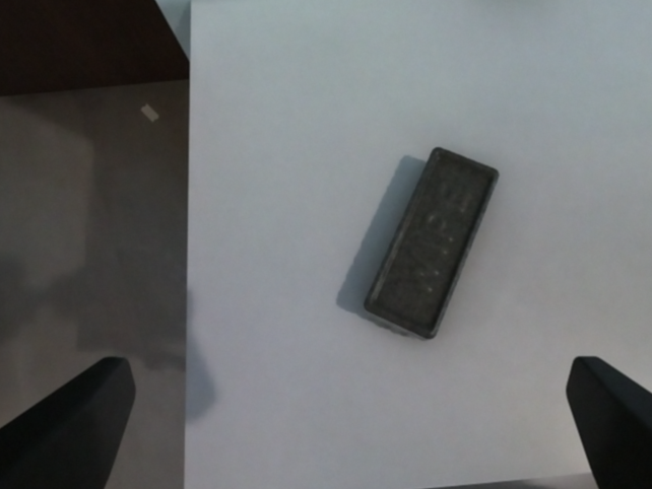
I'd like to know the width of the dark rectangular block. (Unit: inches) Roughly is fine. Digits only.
2

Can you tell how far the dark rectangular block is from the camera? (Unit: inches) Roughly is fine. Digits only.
12

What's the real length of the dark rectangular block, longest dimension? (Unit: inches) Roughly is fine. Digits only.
5

